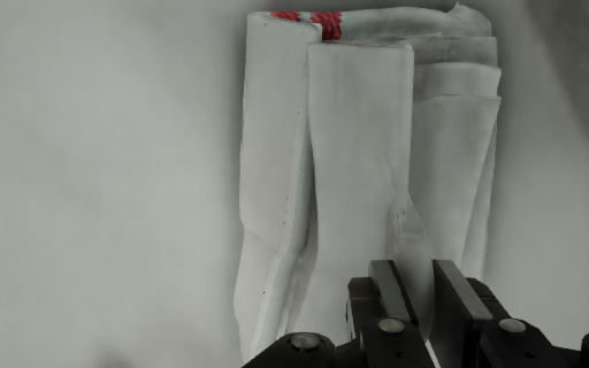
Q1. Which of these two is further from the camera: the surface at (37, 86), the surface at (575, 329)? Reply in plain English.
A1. The surface at (575, 329) is further.

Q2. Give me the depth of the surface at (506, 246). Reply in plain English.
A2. Close to 24.9 centimeters.

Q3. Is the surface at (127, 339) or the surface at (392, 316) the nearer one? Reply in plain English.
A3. The surface at (392, 316) is nearer the lens.

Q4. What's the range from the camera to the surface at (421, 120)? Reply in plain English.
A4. About 22.0 centimeters.

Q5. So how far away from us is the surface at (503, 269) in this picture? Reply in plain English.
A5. I'd estimate 25.2 centimeters.

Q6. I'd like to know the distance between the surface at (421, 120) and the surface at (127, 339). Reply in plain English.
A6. Best guess: 15.6 centimeters.

